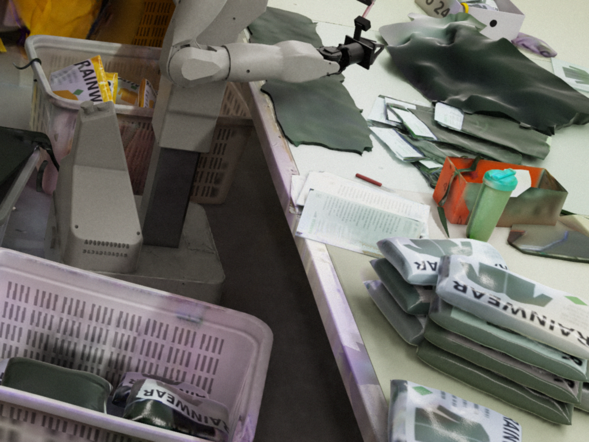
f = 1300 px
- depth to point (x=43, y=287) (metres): 3.43
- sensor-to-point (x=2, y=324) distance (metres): 3.49
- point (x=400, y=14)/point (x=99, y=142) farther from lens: point (x=400, y=14)
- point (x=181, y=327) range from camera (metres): 3.45
